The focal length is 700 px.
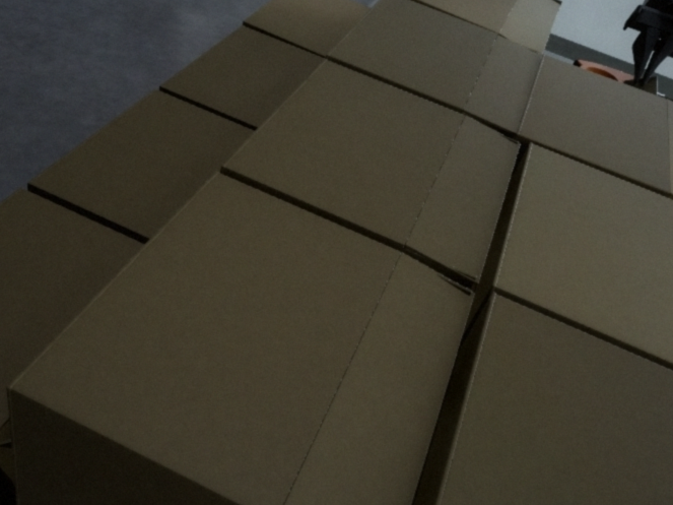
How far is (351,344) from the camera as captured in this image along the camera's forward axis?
327 millimetres

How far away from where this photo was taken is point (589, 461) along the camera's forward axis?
0.312m

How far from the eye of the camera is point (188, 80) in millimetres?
654

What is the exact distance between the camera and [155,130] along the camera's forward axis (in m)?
0.582

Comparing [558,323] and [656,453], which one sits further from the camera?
[558,323]

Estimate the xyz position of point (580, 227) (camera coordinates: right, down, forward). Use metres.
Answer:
(0.154, -0.016, 0.454)

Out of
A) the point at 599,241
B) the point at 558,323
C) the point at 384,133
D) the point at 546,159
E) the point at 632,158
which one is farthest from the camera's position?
the point at 632,158

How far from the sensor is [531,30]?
27.99 inches

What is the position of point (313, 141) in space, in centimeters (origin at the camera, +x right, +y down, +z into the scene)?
(-1.5, -7.1, 44.8)

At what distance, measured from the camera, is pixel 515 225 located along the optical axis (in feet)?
1.434

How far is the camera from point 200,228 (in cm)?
36.0

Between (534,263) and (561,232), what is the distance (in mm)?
45

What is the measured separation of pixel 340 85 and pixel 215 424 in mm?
307

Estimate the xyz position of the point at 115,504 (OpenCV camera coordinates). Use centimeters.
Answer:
(-9.2, 10.4, 28.8)

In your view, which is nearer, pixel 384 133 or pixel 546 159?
pixel 384 133

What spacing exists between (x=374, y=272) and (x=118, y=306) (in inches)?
5.20

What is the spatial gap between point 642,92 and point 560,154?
175 millimetres

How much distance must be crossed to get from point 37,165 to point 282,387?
0.626 metres

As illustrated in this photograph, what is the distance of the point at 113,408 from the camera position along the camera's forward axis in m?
0.269

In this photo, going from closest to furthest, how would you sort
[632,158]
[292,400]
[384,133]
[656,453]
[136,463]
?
[136,463] < [292,400] < [656,453] < [384,133] < [632,158]

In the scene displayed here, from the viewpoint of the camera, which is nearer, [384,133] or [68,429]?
[68,429]

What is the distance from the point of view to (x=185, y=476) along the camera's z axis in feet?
0.845

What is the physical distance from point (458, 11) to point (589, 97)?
160 mm
